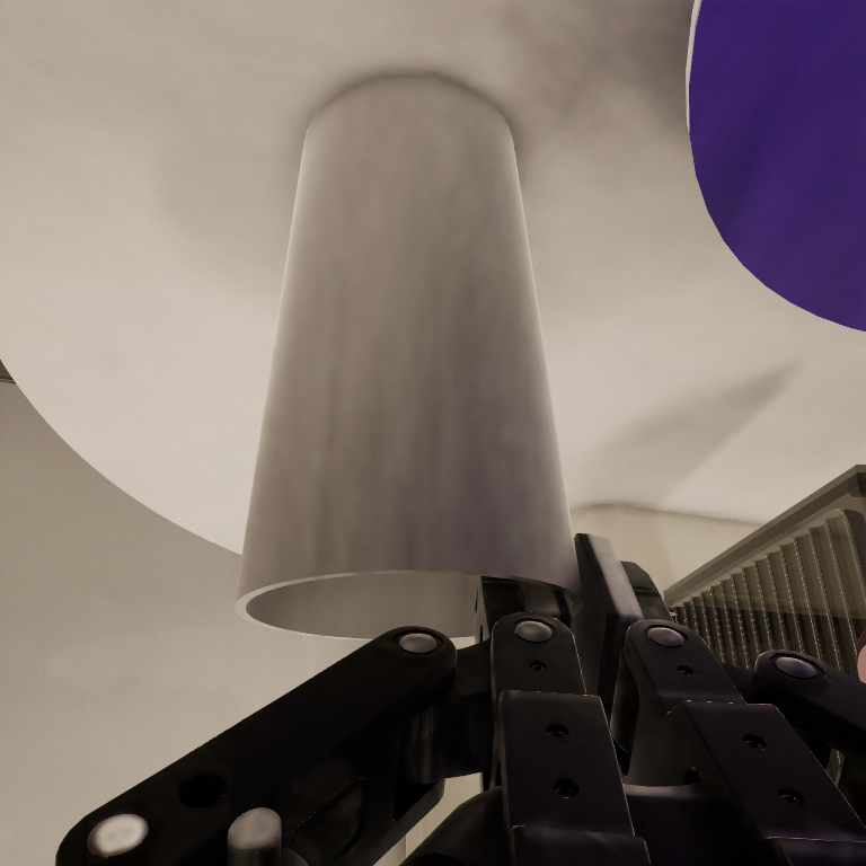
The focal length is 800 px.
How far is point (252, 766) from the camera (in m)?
0.089
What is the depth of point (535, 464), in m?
0.142
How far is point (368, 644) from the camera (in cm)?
11.4
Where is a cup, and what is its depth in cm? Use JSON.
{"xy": [414, 473], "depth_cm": 13.1}
